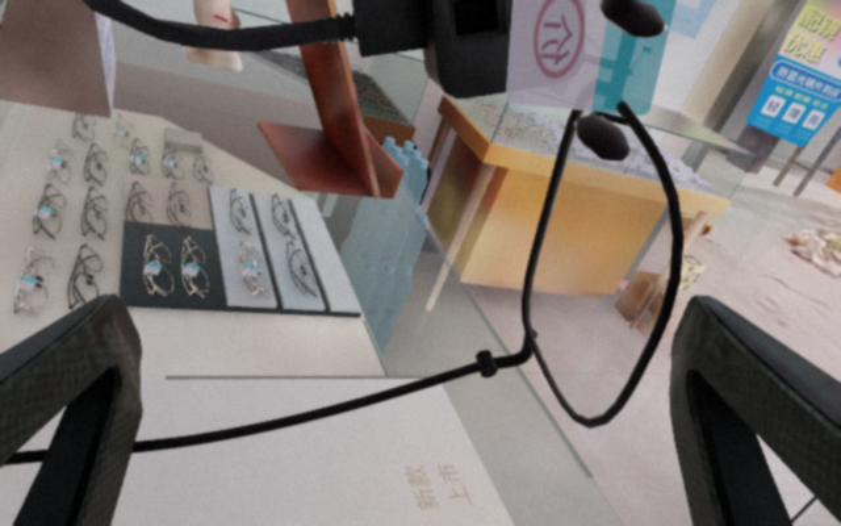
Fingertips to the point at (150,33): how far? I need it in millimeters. 119 mm
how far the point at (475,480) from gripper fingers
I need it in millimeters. 327 mm
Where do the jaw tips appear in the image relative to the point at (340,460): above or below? above
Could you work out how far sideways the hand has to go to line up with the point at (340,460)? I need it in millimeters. left: 47 mm
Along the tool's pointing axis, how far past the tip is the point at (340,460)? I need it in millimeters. 128 mm
